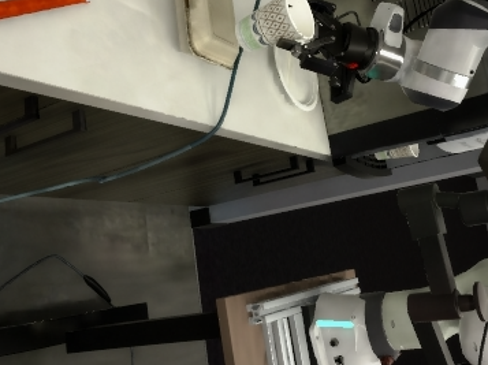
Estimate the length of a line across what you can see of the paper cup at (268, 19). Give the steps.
True size ≈ 13.3 cm
Opposite edges: (235, 26), (311, 11)
Size in the image = √((311 − 235)² + (26 − 11)²) = 77 px
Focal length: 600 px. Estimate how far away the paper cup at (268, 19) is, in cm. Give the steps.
Distance from the camera = focal length × true size / size in the image = 600 × 13.3 / 77 = 103.6 cm
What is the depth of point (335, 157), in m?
1.613
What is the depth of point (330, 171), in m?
1.988
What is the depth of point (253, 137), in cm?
131.0
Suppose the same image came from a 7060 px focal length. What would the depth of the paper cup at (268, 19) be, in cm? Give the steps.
Distance from the camera = focal length × true size / size in the image = 7060 × 13.3 / 77 = 1219.5 cm
